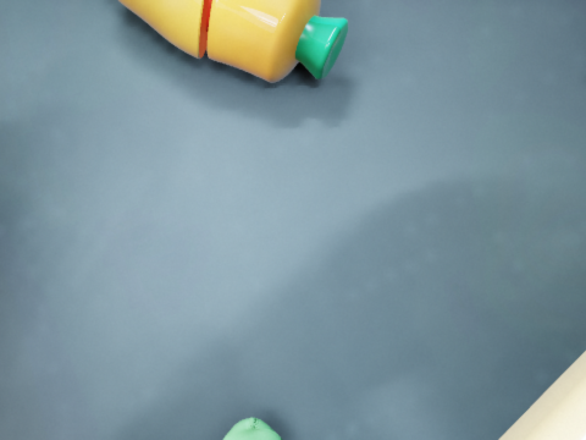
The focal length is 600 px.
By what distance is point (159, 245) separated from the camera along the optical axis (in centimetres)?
17.9

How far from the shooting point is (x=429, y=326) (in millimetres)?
169

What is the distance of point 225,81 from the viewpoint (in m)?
0.201

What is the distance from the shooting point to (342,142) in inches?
7.58

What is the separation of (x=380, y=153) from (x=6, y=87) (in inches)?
4.99

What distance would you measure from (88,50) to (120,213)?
0.064 m

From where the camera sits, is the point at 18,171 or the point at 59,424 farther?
the point at 18,171

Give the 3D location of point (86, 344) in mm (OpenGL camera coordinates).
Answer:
(-58, -35, -167)

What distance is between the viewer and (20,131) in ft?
0.635

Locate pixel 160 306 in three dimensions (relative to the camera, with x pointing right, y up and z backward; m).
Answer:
(-0.038, -0.025, -0.171)

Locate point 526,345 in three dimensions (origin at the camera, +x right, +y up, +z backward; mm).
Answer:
(65, -35, -168)

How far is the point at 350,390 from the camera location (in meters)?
0.163

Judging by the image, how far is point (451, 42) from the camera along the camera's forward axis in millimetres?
208

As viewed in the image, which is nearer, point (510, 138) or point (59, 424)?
point (59, 424)

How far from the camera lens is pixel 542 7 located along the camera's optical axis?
0.214 m

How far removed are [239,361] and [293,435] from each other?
0.96 inches

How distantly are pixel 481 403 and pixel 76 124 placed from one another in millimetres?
149

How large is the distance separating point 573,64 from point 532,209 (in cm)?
5.8

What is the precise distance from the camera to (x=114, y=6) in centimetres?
21.4

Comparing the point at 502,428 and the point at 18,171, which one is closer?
the point at 502,428

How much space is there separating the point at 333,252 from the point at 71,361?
0.080 metres
